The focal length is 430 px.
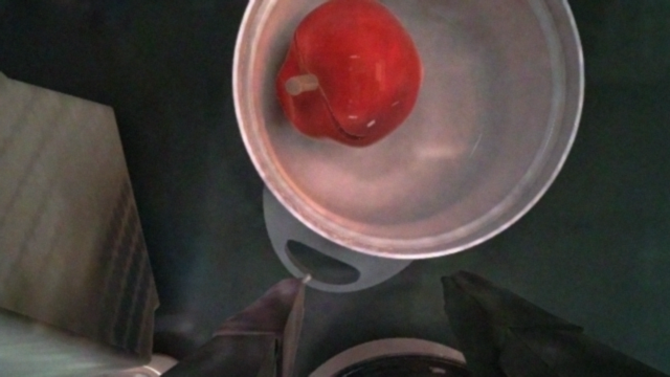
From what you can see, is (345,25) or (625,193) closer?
(345,25)

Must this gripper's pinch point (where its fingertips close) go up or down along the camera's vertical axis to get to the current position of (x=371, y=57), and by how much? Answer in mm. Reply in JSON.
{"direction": "up", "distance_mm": 66}

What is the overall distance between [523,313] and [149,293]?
0.502 ft

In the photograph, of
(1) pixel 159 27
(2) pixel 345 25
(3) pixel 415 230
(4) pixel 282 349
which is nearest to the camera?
(4) pixel 282 349

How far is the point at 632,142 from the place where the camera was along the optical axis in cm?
20.5

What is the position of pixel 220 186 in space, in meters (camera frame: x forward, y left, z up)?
(0.195, 0.052, 0.001)

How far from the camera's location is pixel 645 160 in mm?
205

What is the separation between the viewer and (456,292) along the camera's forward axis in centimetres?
9.8

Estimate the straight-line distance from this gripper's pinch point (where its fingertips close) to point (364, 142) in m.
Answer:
0.058

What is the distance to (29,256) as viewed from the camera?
0.116 m

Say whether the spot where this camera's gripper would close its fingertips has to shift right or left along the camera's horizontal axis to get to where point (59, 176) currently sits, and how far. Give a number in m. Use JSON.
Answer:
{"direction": "left", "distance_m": 0.097}

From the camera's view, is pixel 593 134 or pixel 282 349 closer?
pixel 282 349

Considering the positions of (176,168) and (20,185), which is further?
(176,168)

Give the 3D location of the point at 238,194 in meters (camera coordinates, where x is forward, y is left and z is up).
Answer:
(0.196, 0.044, -0.003)

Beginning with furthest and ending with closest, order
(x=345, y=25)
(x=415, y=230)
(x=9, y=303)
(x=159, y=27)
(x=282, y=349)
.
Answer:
(x=159, y=27) > (x=415, y=230) > (x=345, y=25) > (x=9, y=303) > (x=282, y=349)

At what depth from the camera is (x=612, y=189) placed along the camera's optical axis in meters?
0.206

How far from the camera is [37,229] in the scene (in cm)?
12.1

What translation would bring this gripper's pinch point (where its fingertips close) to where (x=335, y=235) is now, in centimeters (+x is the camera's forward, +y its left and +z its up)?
(3.6, 1.0, 0.8)

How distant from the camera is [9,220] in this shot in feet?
0.365

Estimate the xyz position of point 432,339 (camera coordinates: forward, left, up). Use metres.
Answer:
(0.205, -0.047, -0.072)

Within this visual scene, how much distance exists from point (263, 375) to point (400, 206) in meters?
0.133

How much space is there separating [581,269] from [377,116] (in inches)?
5.38

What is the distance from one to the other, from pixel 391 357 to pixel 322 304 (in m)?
0.045

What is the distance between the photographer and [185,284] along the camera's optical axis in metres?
0.197

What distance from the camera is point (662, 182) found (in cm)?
20.7

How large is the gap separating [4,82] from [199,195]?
8.8 centimetres

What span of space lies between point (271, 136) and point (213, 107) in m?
0.031
